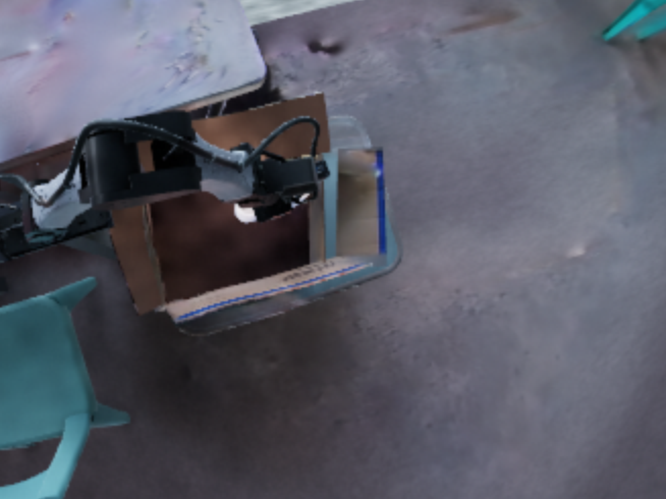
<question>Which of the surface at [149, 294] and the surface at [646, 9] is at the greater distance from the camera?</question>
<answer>The surface at [646, 9]</answer>
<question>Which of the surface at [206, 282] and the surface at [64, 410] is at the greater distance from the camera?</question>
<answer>The surface at [206, 282]</answer>
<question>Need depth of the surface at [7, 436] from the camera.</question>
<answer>1.15 m</answer>
